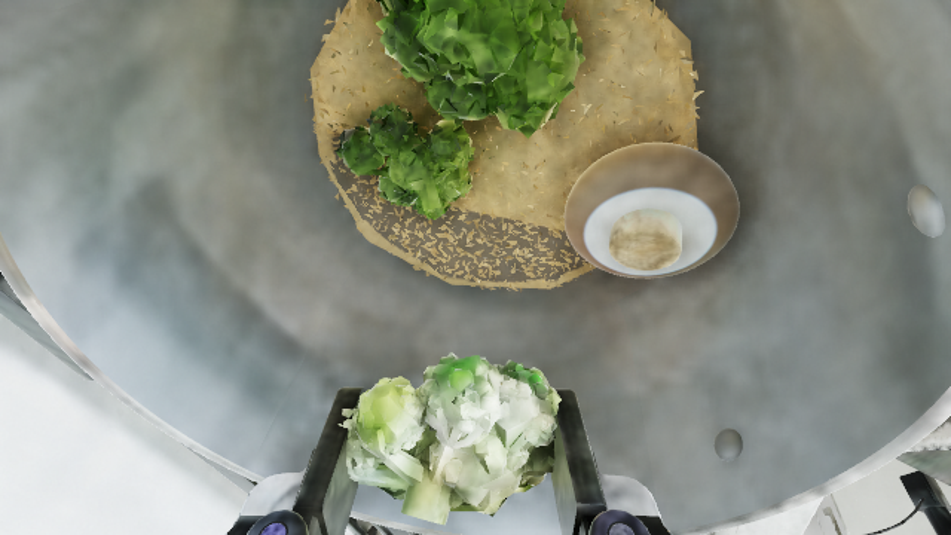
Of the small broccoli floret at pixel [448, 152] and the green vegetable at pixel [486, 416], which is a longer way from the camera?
the small broccoli floret
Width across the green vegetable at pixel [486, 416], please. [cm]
5.6 centimetres
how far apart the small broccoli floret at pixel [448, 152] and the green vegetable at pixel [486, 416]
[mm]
92 millimetres
